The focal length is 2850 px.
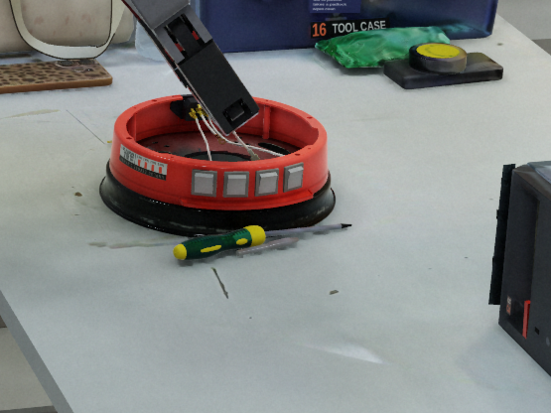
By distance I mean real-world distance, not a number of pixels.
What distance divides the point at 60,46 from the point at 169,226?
0.50 m

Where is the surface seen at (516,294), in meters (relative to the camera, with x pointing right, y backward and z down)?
(0.220, -2.594, 0.080)

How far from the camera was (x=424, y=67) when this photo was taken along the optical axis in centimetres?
323.4

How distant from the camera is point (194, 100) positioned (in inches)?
115.80

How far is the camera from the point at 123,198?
2.82 m

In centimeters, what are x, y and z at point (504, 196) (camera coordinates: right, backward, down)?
(20.8, -259.0, -0.9)

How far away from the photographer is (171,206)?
2.78m

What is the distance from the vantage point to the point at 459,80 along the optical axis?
324.5 centimetres

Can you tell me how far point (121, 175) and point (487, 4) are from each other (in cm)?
72.6

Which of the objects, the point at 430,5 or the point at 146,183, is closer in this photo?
the point at 146,183

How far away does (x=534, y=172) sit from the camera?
8.416 ft

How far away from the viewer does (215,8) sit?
3.27 m

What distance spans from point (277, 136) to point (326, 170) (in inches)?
4.76

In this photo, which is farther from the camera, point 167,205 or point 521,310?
point 167,205

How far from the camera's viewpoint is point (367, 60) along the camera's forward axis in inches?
128.42

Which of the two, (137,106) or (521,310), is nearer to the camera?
(521,310)

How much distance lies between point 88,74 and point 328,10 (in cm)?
31.4
